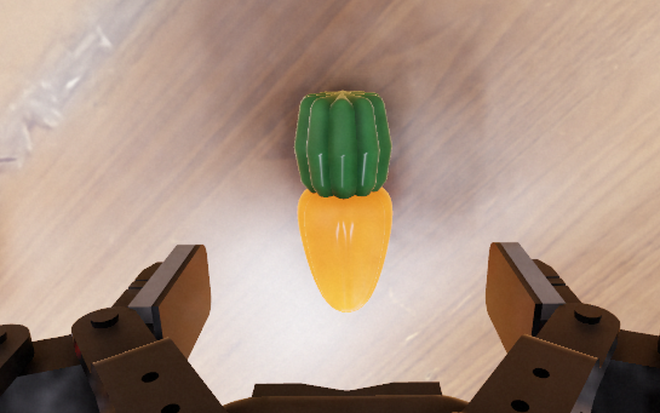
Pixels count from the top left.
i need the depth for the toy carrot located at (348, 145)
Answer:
18.9 cm.
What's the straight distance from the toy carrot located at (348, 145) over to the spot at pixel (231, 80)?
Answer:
6.5 cm.
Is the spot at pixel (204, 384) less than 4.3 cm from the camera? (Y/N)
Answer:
N.
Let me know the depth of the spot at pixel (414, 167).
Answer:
23.0 cm.
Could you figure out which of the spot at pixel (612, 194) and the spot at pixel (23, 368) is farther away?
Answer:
The spot at pixel (612, 194).
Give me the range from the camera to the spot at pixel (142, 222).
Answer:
24.3 cm.
